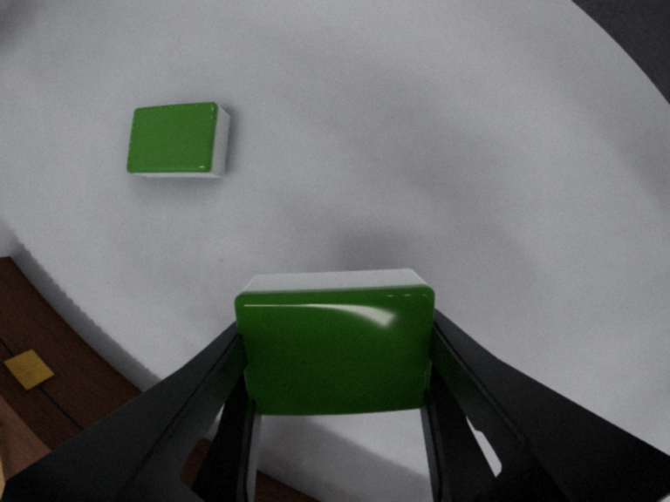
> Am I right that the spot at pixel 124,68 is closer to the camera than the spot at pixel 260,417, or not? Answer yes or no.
no
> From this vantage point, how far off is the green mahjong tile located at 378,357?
approx. 0.085 m
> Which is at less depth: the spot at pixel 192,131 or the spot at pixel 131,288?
the spot at pixel 192,131
